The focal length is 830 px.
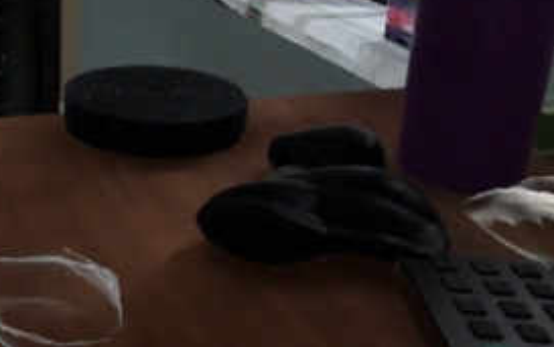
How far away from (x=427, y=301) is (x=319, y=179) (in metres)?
0.098

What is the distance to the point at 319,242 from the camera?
0.376 m

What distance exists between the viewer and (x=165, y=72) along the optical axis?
1.879 feet

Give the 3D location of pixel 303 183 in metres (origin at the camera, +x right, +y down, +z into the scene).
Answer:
(0.013, 0.005, 0.411)

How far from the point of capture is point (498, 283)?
359 mm

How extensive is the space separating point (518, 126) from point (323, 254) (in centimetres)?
16.1

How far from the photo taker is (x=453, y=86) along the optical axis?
464 mm

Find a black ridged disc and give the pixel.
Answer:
(116, 94)

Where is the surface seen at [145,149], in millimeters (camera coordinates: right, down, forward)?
(-77, -15, 483)

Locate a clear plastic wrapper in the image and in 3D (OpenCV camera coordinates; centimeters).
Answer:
(29, 287), at (-9.5, 4.3, 31.9)

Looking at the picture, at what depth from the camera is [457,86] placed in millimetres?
463

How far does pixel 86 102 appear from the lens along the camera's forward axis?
49.8cm

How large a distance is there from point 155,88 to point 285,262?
20.3cm

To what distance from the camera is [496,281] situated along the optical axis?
361mm

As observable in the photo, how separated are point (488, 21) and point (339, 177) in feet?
0.394

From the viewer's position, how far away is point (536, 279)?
1.215ft
